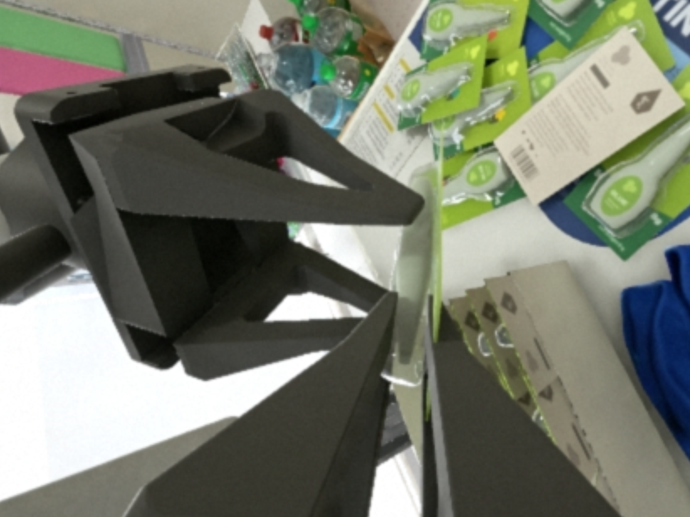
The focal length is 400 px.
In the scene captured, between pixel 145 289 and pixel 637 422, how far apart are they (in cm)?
27.2

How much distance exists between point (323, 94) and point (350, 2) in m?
0.406

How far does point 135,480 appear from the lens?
44.3 cm

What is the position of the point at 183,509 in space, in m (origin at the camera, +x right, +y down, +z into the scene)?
(-0.015, 0.025, 0.047)

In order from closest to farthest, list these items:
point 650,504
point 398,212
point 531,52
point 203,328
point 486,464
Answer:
point 486,464
point 398,212
point 203,328
point 650,504
point 531,52

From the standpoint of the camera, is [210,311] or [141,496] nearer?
[141,496]

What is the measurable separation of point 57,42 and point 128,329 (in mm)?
1808

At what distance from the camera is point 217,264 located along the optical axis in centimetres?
19.4

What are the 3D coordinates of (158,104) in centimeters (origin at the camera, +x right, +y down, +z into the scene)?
(-5.9, -5.4, 14.8)

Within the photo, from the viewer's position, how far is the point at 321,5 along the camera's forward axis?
1.521 metres

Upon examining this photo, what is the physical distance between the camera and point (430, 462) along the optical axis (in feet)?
0.300

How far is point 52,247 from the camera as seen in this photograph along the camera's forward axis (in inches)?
6.01

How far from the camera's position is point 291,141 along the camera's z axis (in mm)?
146

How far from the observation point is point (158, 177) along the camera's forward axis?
4.43 inches

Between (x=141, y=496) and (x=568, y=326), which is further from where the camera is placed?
(x=568, y=326)

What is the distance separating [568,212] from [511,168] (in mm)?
54

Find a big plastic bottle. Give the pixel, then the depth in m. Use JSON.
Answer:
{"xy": [331, 27], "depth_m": 1.436}

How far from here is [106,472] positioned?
44.1 cm
